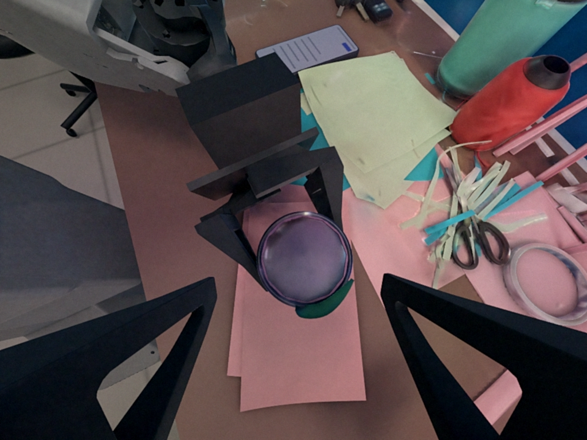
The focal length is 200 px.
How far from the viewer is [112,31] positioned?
6.49 inches

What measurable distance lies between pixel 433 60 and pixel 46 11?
0.464m

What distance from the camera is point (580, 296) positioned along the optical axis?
221 mm

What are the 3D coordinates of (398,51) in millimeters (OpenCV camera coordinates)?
(180, -289, 336)

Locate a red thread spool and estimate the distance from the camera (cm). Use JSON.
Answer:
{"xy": [490, 105], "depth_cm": 23.0}

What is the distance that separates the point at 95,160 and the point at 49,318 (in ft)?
3.996

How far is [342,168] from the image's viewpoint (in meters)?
0.150

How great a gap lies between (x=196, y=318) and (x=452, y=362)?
0.267m

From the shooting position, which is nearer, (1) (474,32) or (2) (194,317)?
(2) (194,317)

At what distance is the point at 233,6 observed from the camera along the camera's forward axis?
372mm

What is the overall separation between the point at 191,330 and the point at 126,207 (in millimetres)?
257

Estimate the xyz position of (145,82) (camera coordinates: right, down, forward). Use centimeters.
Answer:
(-12.7, -11.8, 16.8)

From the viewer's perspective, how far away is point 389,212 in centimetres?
25.4

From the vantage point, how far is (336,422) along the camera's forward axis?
0.639ft

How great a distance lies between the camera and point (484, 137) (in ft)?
0.832

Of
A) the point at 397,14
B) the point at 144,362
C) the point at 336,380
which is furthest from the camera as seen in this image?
the point at 144,362

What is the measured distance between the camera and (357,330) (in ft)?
0.697

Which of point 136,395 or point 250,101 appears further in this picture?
point 136,395

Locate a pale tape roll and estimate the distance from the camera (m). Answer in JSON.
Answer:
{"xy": [509, 268], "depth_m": 0.224}
